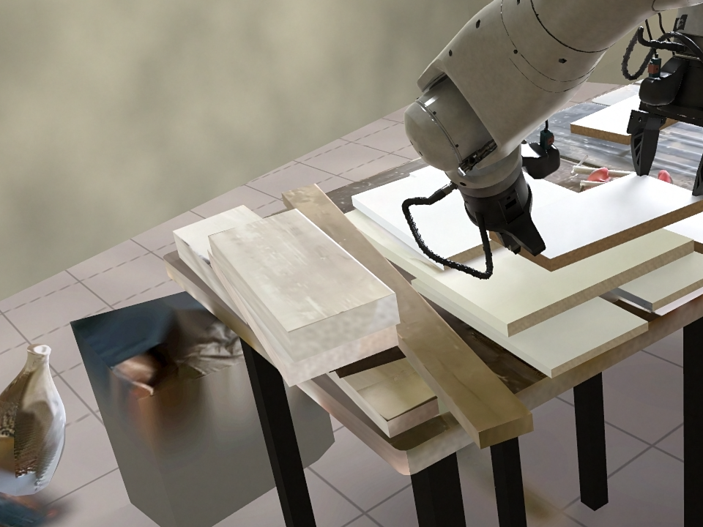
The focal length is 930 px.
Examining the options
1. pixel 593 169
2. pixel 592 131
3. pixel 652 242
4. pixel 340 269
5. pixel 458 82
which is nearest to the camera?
pixel 458 82

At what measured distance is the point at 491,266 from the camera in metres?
0.946

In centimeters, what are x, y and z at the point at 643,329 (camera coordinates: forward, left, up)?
(101.1, -31.6, -7.2)

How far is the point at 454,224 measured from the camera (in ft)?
4.057

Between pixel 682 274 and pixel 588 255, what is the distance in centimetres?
11.6

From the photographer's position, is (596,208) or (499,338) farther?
(596,208)

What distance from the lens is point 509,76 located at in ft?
2.453

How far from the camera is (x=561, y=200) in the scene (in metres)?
1.188

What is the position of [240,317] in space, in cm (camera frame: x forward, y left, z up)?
(118.7, 14.3, -6.9)

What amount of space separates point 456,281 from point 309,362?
0.261m

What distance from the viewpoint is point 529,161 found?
0.969 metres

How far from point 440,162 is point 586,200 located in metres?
0.381

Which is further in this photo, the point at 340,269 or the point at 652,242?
the point at 652,242

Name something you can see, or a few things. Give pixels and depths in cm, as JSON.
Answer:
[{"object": "red clamp", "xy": [600, 177], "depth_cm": 137.4}, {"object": "pale board", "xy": [579, 345], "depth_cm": 99.1}, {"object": "white board", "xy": [584, 235], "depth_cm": 109.1}]

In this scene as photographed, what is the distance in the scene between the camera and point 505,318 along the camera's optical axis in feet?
3.378

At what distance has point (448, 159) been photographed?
2.825ft

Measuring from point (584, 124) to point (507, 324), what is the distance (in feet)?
2.224

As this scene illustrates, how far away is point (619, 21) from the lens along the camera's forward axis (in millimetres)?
658
